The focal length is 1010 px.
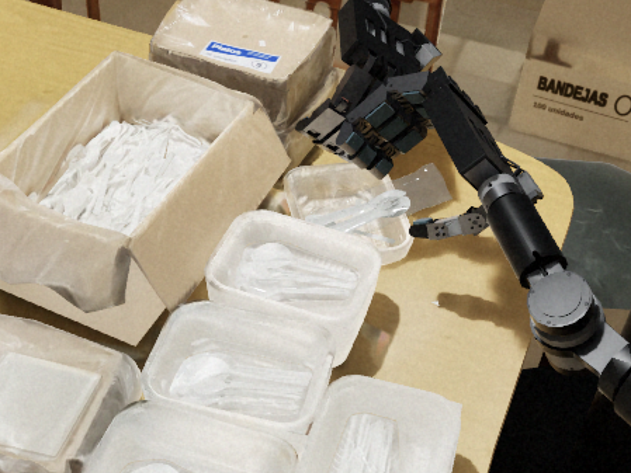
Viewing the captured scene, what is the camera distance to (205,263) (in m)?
1.182

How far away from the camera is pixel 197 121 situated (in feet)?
4.409

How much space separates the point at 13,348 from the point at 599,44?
2065 millimetres

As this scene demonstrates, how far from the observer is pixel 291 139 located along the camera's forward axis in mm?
1392

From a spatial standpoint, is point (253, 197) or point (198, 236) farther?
point (253, 197)

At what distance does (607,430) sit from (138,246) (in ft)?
2.212

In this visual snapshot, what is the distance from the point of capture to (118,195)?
1.316 metres

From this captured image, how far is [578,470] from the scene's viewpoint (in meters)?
1.424

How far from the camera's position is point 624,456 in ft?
4.348

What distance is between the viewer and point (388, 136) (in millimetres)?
1196

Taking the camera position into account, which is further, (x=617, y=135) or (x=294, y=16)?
(x=617, y=135)

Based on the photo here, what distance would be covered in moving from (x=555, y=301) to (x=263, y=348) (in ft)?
1.127

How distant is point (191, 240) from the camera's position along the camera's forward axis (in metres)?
1.166

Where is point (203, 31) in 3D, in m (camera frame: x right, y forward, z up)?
(-0.155, 1.433, 0.285)

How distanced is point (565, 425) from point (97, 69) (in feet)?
3.002

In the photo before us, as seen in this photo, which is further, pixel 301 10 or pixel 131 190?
pixel 301 10

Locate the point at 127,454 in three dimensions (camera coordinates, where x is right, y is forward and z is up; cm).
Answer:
(-18.7, 101.0, -21.6)
